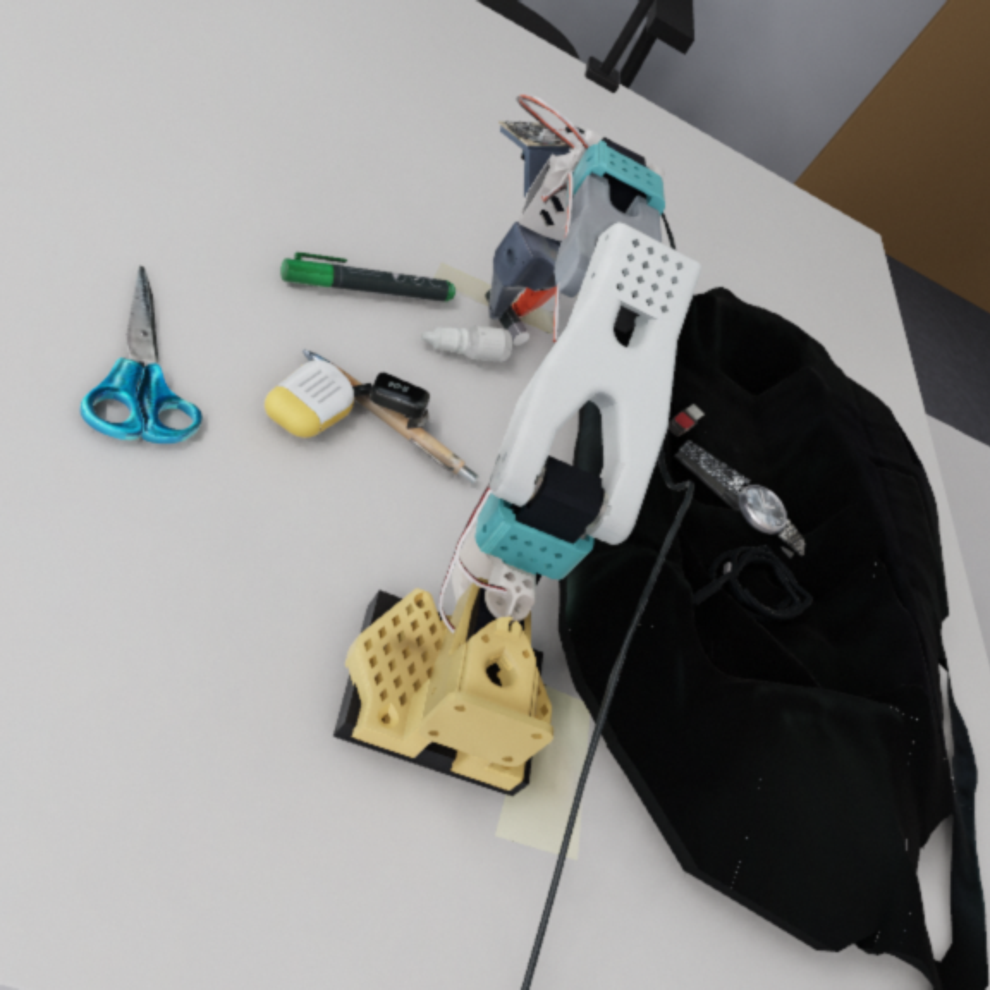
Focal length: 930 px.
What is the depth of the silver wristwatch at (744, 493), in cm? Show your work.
Physical size ≈ 11.3 cm
Edges: (685, 442), (804, 545)
Apparent size = √((804 - 685)² + (545 - 442)²) = 157 px
Distance from the camera = focal length · physical size / apparent size = 930 · 11.3 / 157 = 66.9 cm
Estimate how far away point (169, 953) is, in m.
0.371
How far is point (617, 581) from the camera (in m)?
0.528
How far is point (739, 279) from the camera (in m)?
0.918
